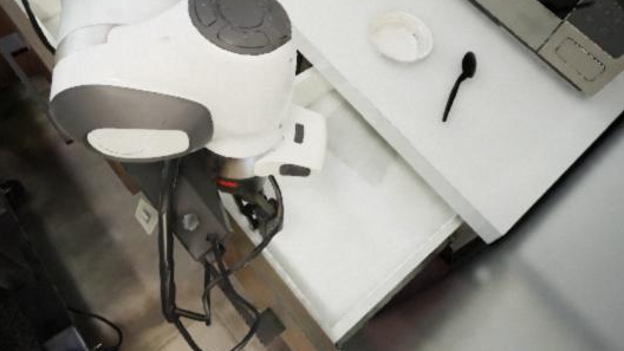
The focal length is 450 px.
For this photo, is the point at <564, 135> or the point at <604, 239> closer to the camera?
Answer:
the point at <604, 239>
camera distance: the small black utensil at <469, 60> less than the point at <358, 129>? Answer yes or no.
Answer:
yes
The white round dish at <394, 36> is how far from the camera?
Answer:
66.0 centimeters
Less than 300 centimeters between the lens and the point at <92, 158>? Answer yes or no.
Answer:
yes
